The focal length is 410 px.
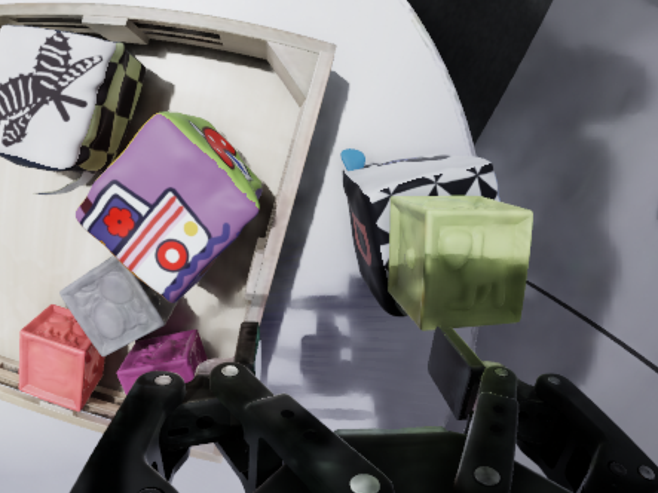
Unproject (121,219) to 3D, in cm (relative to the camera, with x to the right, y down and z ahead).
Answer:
(-10.9, -1.7, 20.0)

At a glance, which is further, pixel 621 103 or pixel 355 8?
pixel 621 103

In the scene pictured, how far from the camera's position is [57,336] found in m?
0.243

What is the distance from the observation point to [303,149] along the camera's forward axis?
236 millimetres

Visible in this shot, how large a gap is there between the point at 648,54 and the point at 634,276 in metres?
0.594

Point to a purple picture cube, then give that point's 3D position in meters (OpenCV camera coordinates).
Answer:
[144, 199], at (-0.094, -0.026, 0.199)

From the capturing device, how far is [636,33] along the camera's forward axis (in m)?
0.786

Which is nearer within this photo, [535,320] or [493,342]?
[535,320]

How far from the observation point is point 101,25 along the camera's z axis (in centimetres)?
20.5

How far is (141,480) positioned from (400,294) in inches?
6.52

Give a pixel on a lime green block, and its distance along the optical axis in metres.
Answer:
(486, 242), 0.177 metres

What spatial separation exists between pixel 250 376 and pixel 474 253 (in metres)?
0.114

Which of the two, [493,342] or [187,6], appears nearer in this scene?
[187,6]

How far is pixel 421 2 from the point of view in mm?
1261

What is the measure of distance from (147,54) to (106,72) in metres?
0.074

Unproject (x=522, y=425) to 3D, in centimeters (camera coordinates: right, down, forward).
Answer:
(6.5, 5.5, 11.7)

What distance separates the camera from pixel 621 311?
0.560 m

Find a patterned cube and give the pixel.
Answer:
(60, 91)

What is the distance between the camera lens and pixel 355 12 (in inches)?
10.68

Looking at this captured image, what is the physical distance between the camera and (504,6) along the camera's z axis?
1295mm
